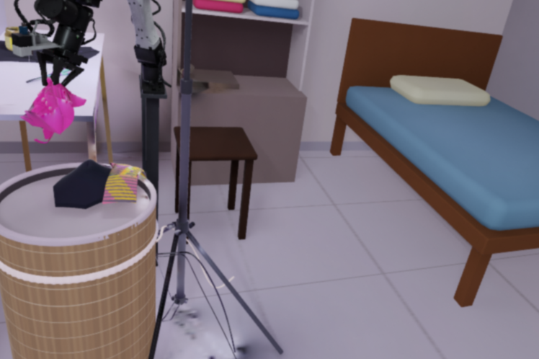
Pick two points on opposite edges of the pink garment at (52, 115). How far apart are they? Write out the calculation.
True size ≈ 10.1 cm
Edges: (33, 101), (68, 126)
Size in the image = √((68 − 33)² + (126 − 101)²) = 43 px
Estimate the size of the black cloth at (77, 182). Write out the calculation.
True size ≈ 12.9 cm
Edges: (57, 181), (105, 185)
Size in the image = √((105 − 57)² + (185 − 181)²) = 48 px
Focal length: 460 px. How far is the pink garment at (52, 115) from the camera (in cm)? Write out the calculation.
Distance = focal length × true size ÷ size in the image = 460 × 10.1 ÷ 43 = 108.0 cm
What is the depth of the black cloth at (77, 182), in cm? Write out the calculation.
Distance = focal length × true size ÷ size in the image = 460 × 12.9 ÷ 48 = 123.6 cm
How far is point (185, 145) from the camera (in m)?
1.398
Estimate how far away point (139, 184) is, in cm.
136.9
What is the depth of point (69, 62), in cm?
107.9
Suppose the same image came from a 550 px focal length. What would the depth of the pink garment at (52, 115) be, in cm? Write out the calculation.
Distance = focal length × true size ÷ size in the image = 550 × 10.1 ÷ 43 = 129.2 cm
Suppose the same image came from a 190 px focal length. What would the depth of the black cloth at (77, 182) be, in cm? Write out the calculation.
Distance = focal length × true size ÷ size in the image = 190 × 12.9 ÷ 48 = 51.1 cm
